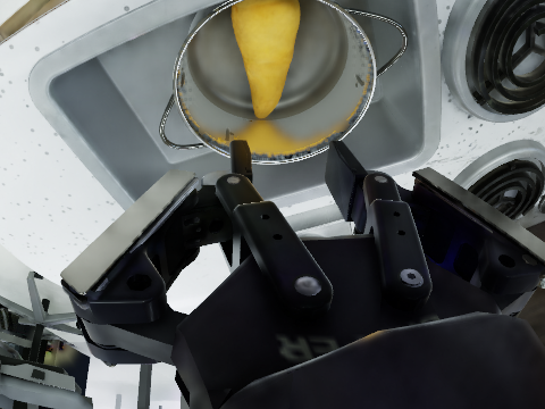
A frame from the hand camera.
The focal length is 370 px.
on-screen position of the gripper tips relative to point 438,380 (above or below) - Above.
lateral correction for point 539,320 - Right.
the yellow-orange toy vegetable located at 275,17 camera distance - 0.21 metres.
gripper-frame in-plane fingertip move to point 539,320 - Right by 0.31 metres; down by 0.19 metres.
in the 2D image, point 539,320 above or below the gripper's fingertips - Below.
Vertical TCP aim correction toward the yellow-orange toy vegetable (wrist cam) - Up.
